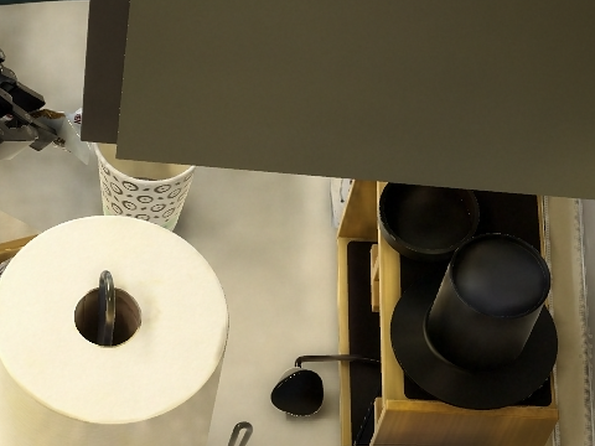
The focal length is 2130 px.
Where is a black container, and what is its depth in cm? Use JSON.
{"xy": [500, 333], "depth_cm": 137.3}
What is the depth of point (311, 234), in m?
1.71
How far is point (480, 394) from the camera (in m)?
1.41
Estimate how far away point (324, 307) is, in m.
1.67
